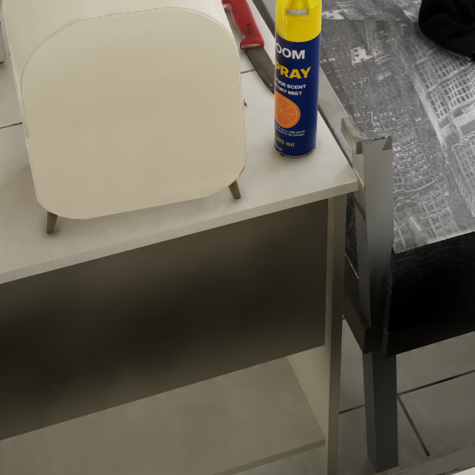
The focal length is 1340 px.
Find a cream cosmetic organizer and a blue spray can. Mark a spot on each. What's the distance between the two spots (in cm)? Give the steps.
Cream cosmetic organizer: at (117, 19), depth ≈ 147.2 cm
Blue spray can: at (299, 120), depth ≈ 174.6 cm
Difference in the image plane ≈ 21.2 cm
Depth difference = 174.6 − 147.2 = 27.4 cm
Total distance = √(difference in the image plane² + depth difference²) = √(21.2² + 27.4²) = 34.6 cm
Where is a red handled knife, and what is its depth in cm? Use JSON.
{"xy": [260, 59], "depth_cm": 194.0}
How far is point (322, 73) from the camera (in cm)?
195.4
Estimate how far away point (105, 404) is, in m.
1.917
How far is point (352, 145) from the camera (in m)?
1.722
